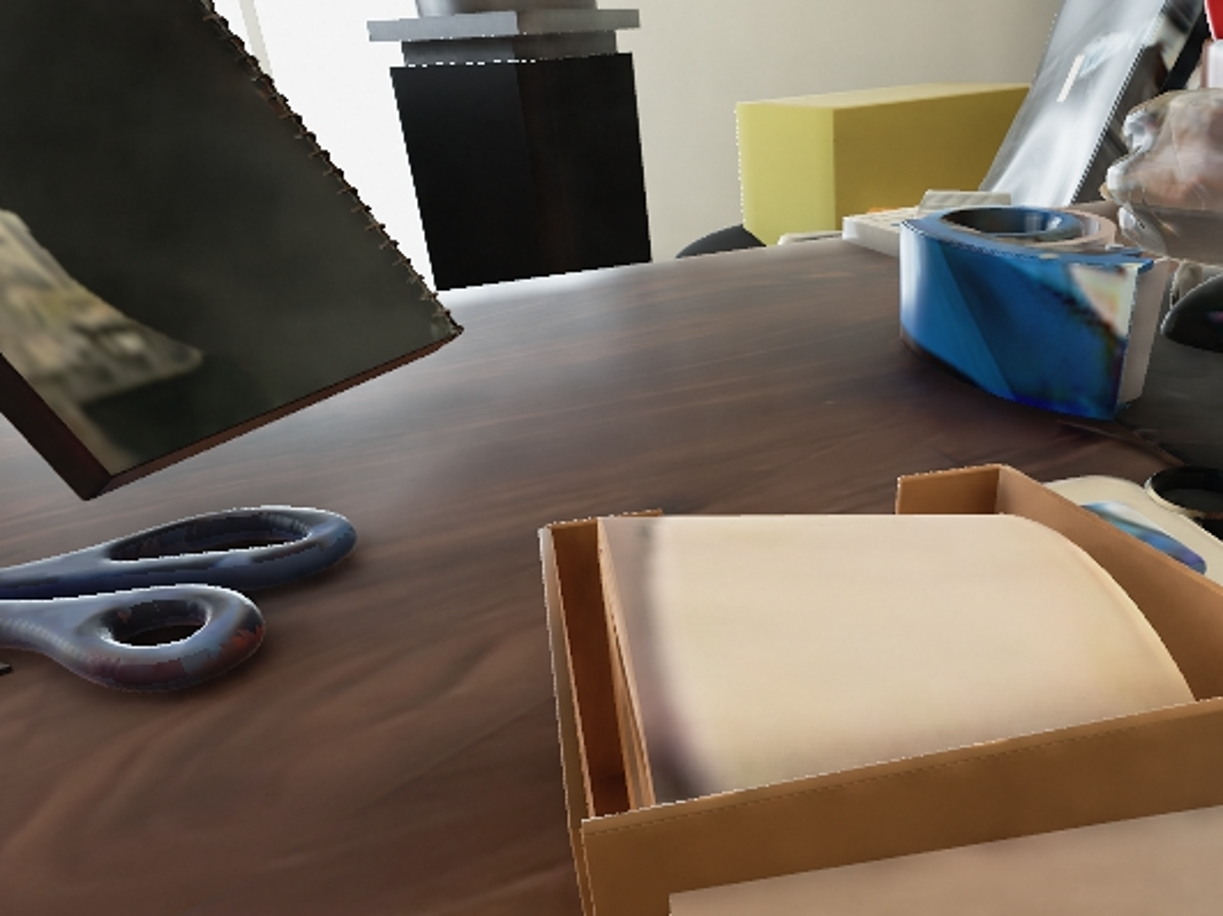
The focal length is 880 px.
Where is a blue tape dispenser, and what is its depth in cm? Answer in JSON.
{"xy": [988, 287], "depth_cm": 34.2}
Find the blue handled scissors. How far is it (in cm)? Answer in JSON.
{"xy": [65, 624], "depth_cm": 22.7}
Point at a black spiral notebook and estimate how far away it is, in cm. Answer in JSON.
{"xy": [201, 248], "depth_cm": 29.1}
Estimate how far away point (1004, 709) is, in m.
0.10
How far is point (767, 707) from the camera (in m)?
0.10
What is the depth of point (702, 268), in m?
0.58
